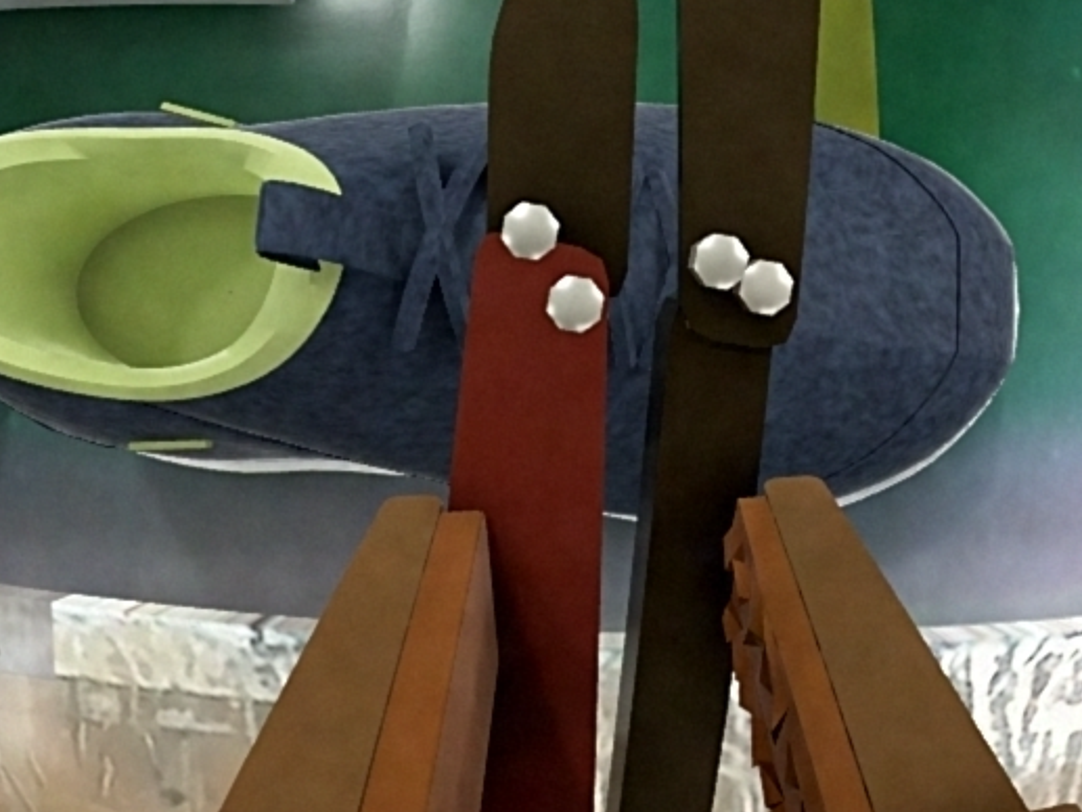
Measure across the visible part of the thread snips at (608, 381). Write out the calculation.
Physical span ~ 2.3 cm
Opposite edges: (462, 368), (767, 396)
Apparent span = sqrt((767 - 462)**2 + (396 - 368)**2) = 306 px
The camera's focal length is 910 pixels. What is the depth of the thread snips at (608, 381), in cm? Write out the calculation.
Depth = focal length * physical span / apparent span = 910 * 2.3 / 306 = 6.8 cm
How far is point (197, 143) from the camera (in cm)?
15.9
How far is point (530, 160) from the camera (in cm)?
6.5
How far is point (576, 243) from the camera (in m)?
0.066
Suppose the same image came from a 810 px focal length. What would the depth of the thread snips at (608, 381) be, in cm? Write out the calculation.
Depth = focal length * physical span / apparent span = 810 * 2.3 / 306 = 6.1 cm
